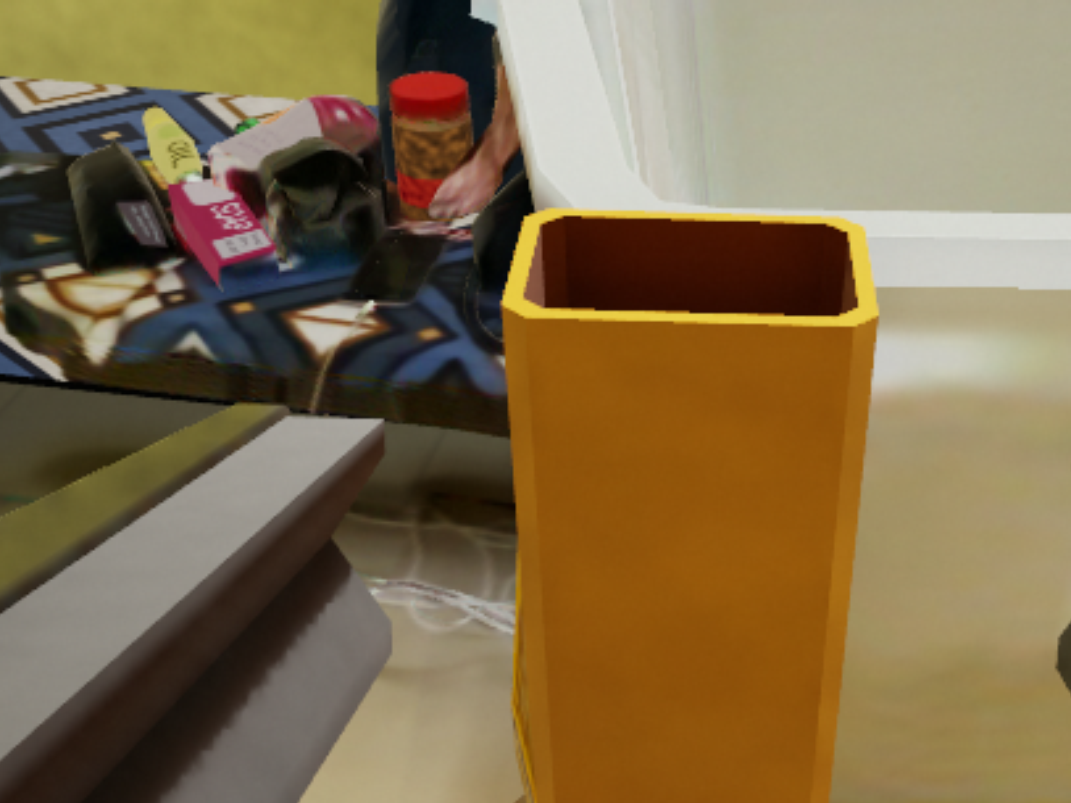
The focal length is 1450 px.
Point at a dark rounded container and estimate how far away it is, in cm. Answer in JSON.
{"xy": [348, 211], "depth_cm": 157.2}
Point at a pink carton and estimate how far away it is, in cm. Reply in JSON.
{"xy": [201, 209], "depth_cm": 158.0}
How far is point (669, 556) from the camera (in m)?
0.143
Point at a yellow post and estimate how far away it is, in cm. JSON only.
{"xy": [756, 325], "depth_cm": 12.8}
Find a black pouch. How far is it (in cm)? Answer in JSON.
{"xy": [109, 190], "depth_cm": 161.5}
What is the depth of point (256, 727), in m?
0.089
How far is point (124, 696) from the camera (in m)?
0.064
